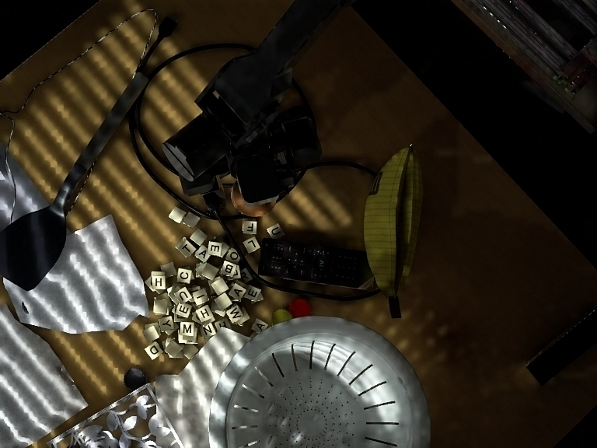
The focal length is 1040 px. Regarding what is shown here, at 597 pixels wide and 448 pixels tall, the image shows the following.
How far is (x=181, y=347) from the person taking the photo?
4.643 ft

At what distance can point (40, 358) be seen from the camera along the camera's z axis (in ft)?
4.620

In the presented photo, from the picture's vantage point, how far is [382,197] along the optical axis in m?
1.438

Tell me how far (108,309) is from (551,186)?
3.929ft

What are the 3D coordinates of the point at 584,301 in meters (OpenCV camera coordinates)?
(0.407, 0.110, 1.482)

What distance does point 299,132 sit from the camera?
1.348 m

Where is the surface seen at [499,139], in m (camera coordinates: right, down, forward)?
(0.441, -0.185, 2.287)

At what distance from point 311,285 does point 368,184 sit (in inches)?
6.57

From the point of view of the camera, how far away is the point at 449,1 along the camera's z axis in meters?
1.513

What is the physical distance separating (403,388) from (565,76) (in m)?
0.495

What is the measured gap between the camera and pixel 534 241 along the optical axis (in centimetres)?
149.1

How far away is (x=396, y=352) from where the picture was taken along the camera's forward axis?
127.2 centimetres

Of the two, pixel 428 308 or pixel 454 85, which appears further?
pixel 454 85

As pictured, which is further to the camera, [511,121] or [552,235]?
[511,121]

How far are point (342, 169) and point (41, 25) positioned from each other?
3.435ft

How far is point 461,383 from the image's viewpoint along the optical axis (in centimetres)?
145.1
